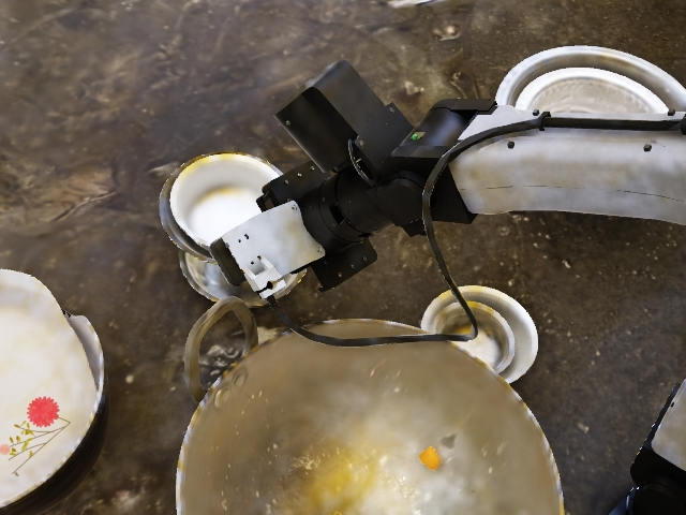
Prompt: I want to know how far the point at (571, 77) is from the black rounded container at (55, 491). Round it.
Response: My estimate is 68 centimeters.

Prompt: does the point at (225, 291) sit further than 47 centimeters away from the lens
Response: yes

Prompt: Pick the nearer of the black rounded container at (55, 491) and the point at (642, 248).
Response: The black rounded container at (55, 491) is closest.

